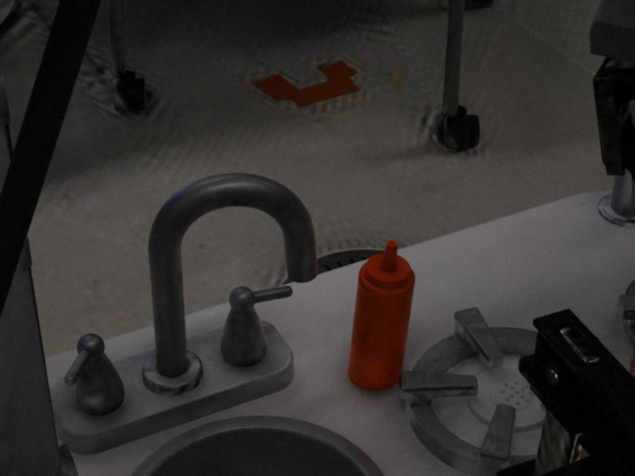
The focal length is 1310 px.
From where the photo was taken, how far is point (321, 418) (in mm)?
829

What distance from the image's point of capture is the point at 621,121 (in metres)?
0.704

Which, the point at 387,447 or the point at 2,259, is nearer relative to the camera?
the point at 2,259

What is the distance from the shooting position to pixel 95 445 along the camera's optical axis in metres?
0.801

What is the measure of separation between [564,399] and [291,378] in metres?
0.430

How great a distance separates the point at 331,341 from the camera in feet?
2.912

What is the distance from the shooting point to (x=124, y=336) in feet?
2.925

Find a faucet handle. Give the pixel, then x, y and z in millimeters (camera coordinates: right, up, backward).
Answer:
(239, 331), at (-50, -60, -831)

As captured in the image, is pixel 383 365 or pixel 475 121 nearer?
pixel 383 365

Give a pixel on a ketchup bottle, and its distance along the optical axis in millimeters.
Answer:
[392,316], 807 millimeters

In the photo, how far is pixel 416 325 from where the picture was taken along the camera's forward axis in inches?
35.48

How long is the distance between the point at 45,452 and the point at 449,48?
1385 millimetres

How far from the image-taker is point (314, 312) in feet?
2.991

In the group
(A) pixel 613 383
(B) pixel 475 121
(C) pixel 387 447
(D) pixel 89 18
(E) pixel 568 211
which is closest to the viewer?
(D) pixel 89 18

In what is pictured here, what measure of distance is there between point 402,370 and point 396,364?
0.018m

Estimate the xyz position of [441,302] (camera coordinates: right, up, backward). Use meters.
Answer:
(0.087, -0.046, -0.920)

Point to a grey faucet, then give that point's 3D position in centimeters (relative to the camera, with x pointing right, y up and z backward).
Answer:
[269, 192], at (-2.8, 2.6, -75.4)

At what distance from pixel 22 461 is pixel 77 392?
305 mm

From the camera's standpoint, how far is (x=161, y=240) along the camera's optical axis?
29.98 inches

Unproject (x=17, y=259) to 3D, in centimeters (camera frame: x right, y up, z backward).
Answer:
(-2.6, -0.2, -11.5)
